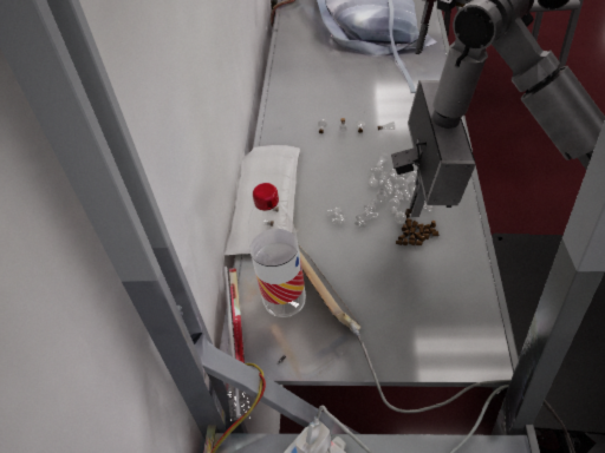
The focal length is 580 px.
What depth would a depth sensor at the camera report for the clear water bottle at 272,274?
Answer:
75.9 cm
Is it the case that the spot at pixel 298,111 is closer to the camera than the spot at pixel 492,417? Answer yes or no.
Answer:
yes
Tell me the distance from the viewpoint to the spot at pixel 557,387.
Answer:
116.6 cm
Tell me the distance from the viewpoint to the spot at pixel 494,441.
Answer:
70.1 cm
distance camera the spot at pixel 221,306
Answer:
90.6 cm
How long would a straight line from the clear water bottle at 272,274 to the spot at pixel 34,185 be?
Answer:
40.6 cm
What depth would a depth sensor at the camera report for the spot at pixel 103,127?
Answer:
44.6 cm
